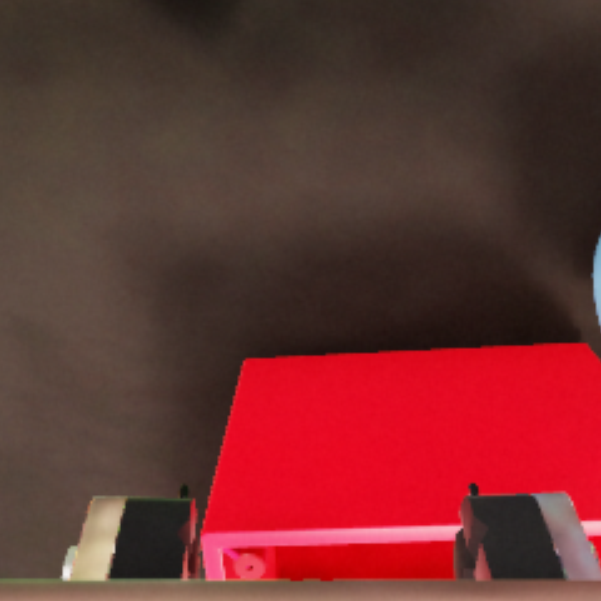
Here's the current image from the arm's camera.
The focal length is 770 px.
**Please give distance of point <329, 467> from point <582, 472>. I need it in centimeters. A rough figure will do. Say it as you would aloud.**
five centimetres

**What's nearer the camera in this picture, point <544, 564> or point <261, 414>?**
point <544, 564>

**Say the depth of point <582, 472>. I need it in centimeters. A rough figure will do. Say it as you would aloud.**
sixteen centimetres

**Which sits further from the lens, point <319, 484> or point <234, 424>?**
point <234, 424>

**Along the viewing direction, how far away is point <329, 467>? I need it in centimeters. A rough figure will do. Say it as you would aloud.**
seventeen centimetres

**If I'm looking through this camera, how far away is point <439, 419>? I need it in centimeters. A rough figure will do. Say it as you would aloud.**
nineteen centimetres

